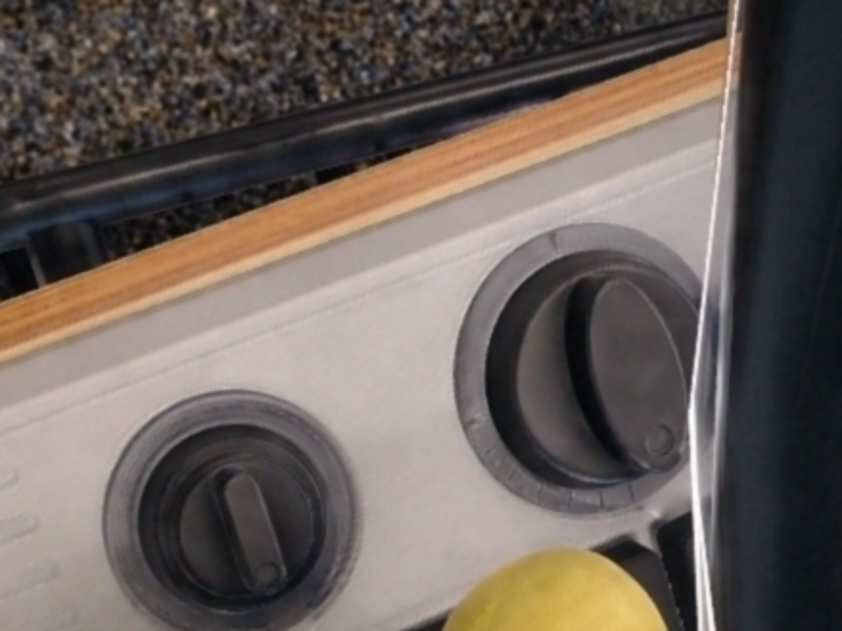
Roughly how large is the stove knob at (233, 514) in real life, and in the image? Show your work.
Physical size ~ 3.5 cm
Edges: (233, 424), (233, 613)
Size in the image = 613 - 424 = 189 px
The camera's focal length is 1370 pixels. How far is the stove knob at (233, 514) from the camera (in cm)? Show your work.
Depth = focal length * physical size / size in the image = 1370 * 3.5 / 189 = 25.4 cm
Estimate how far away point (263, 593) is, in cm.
24.4
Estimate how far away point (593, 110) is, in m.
0.286
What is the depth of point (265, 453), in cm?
25.3
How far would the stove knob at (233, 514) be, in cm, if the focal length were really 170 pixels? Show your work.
Depth = focal length * physical size / size in the image = 170 * 3.5 / 189 = 3.1 cm
